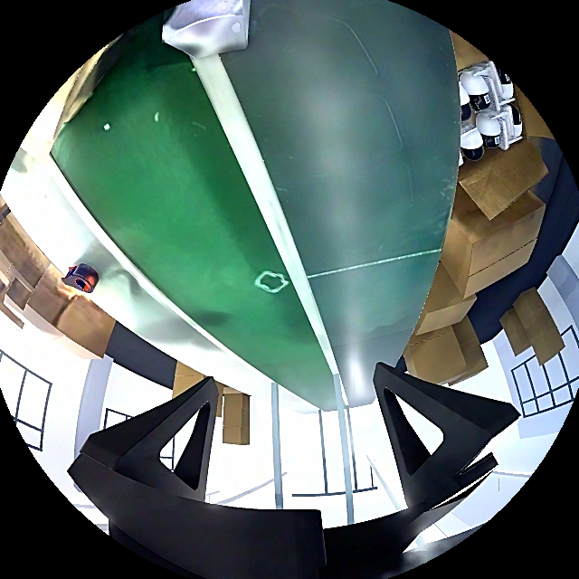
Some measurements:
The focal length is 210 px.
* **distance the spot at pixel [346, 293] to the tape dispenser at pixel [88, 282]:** 81.5 centimeters
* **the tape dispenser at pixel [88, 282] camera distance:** 44.0 centimeters
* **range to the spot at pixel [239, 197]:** 37.3 centimeters
